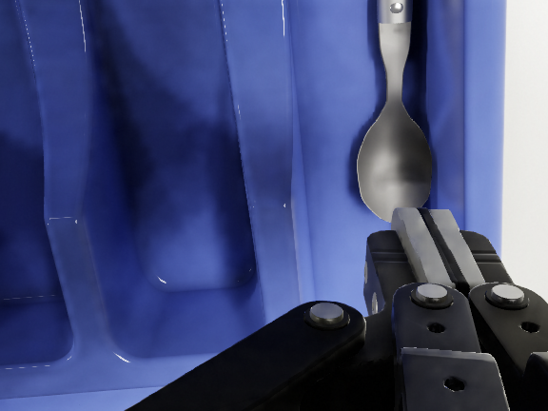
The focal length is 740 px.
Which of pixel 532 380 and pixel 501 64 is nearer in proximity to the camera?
pixel 532 380

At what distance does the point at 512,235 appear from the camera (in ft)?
0.943

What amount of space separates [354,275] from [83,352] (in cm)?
10.7

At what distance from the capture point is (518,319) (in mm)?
118

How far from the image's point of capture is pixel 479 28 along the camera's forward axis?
8.35 inches

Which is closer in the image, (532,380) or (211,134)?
(532,380)

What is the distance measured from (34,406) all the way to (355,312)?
0.245 metres

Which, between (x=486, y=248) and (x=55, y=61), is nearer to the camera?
(x=486, y=248)

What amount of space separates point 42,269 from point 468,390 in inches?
9.18

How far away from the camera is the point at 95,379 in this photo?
26.2cm

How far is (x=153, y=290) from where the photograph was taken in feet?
0.955

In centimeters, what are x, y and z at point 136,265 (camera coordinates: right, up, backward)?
(-5.3, -2.3, -28.6)

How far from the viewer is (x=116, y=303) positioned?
26.5 centimetres

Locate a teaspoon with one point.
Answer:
[407,153]

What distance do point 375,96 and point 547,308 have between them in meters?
0.154

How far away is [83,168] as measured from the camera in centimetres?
24.5

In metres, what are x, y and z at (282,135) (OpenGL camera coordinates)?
(0.003, 0.023, -0.245)

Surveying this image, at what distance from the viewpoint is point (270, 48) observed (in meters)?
0.250
